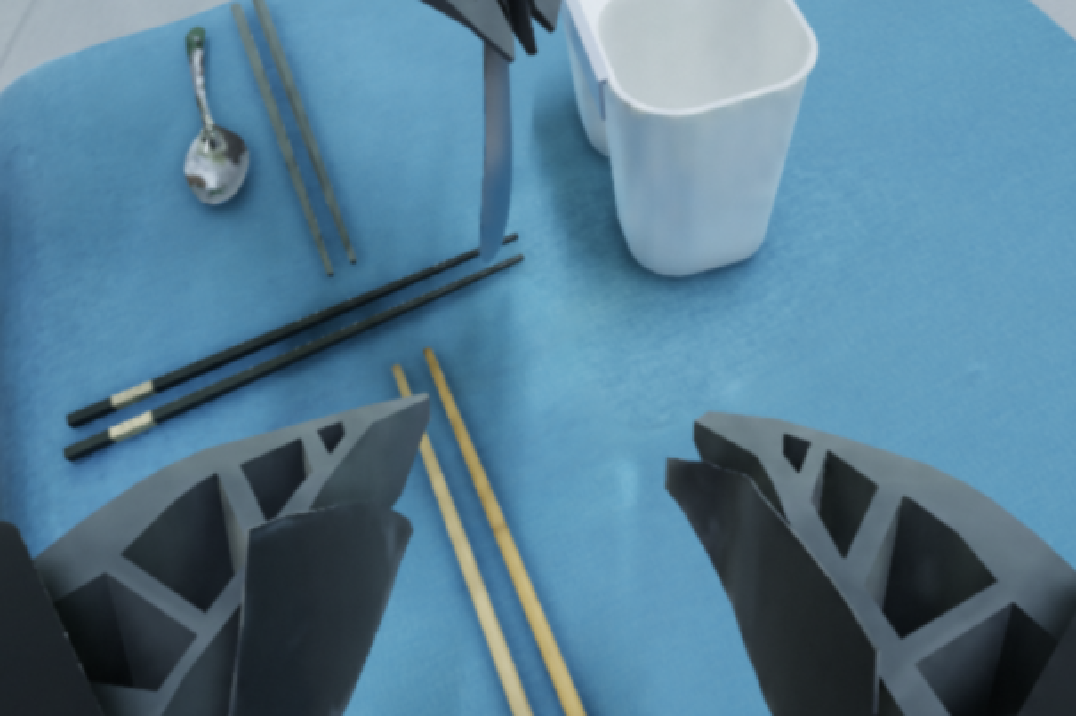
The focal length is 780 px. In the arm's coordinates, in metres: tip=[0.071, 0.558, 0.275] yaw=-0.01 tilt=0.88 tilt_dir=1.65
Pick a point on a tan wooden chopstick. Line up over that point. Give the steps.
Tan wooden chopstick: pixel (573, 709)
Where the gripper would land: (615, 638)
Error right in the picture ≈ -0.016 m
Error up in the picture ≈ -0.026 m
Picture right, in the arm's axes = (cos(yaw), sin(yaw)) = (cos(-0.01), sin(-0.01)) = (1.000, -0.010)
Picture up, in the arm's axes = (-sin(yaw), cos(yaw)) = (0.010, 1.000)
Move = error right × picture right + error up × picture up = -0.016 × (1.000, -0.010) + (-0.026) × (0.010, 1.000) = (-0.016, -0.026) m
Goal = tip + move = (0.071, 0.558) + (-0.016, -0.026) = (0.055, 0.532) m
Distance to move = √((-0.016)² + (-0.026)²) = 0.031 m
Lined up before moving (within 0.02 m)? 0.031 ≥ 0.02, so no
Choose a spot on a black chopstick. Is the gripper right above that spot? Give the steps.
Black chopstick: pixel (153, 388)
Where the gripper would land: (615, 638)
Error right in the picture ≈ -0.228 m
Error up in the picture ≈ 0.112 m
Picture right, in the arm's axes = (cos(yaw), sin(yaw)) = (cos(-0.01), sin(-0.01)) = (1.000, -0.010)
Picture up, in the arm's axes = (-sin(yaw), cos(yaw)) = (0.010, 1.000)
Move = error right × picture right + error up × picture up = -0.228 × (1.000, -0.010) + 0.112 × (0.010, 1.000) = (-0.227, 0.114) m
Goal = tip + move = (0.071, 0.558) + (-0.227, 0.114) = (-0.156, 0.672) m
Distance to move = √((-0.227)² + 0.114²) = 0.254 m
Lined up (within 0.02 m)? 0.254 ≥ 0.02, so no
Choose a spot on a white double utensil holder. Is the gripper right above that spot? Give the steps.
White double utensil holder: pixel (674, 70)
Where the gripper would land: (615, 638)
Error right in the picture ≈ 0.032 m
Error up in the picture ≈ 0.236 m
Picture right, in the arm's axes = (cos(yaw), sin(yaw)) = (cos(-0.01), sin(-0.01)) = (1.000, -0.010)
Picture up, in the arm's axes = (-sin(yaw), cos(yaw)) = (0.010, 1.000)
Move = error right × picture right + error up × picture up = 0.032 × (1.000, -0.010) + 0.236 × (0.010, 1.000) = (0.034, 0.236) m
Goal = tip + move = (0.071, 0.558) + (0.034, 0.236) = (0.105, 0.794) m
Distance to move = √(0.034² + 0.236²) = 0.238 m
Lined up (within 0.02 m)? 0.238 ≥ 0.02, so no
